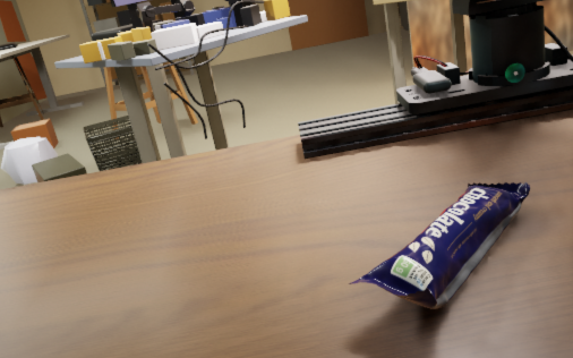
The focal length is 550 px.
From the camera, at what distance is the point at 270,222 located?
38.9 cm

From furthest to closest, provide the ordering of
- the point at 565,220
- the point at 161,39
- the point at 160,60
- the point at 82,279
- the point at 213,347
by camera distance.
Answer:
the point at 161,39 → the point at 160,60 → the point at 82,279 → the point at 565,220 → the point at 213,347

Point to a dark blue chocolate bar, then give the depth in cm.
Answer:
[415,274], 25.0 cm

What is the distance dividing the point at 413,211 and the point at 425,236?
89 mm

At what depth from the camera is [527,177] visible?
38.0 centimetres

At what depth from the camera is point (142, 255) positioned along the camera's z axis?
0.377 meters

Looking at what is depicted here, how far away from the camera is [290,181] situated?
0.456 metres

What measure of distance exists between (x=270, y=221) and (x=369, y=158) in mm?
128

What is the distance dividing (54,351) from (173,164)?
0.295 metres

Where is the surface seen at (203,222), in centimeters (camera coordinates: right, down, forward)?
(-6.2, 3.3, 41.1)

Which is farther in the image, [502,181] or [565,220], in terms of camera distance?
[502,181]

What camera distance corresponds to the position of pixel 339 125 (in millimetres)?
514

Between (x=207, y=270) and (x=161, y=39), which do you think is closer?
(x=207, y=270)

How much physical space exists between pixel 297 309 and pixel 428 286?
0.233ft

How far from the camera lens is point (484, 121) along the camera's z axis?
49.4 centimetres

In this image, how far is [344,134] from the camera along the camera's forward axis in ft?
1.624

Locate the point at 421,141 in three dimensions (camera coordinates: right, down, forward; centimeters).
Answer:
(12.1, -3.4, 49.0)

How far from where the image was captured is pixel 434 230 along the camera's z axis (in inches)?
10.98
